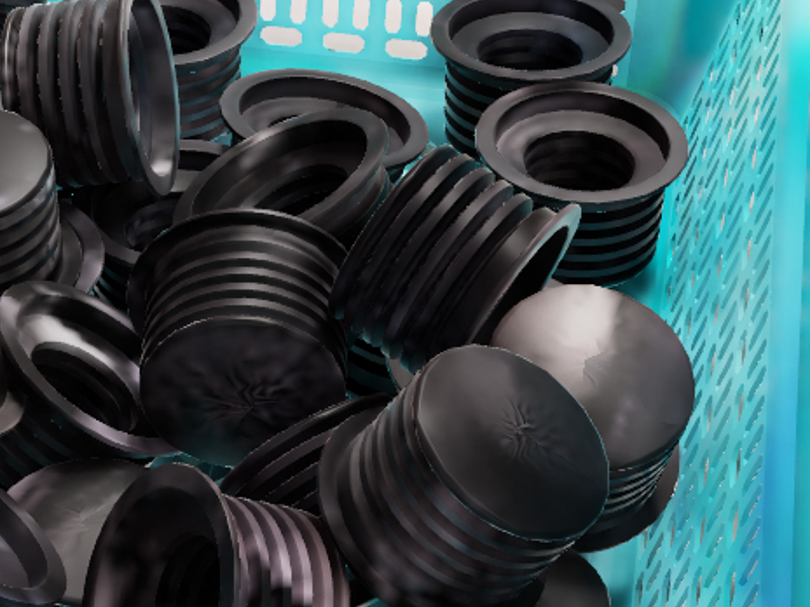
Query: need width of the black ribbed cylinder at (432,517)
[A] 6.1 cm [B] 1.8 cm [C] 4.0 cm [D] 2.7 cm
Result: [C] 4.0 cm
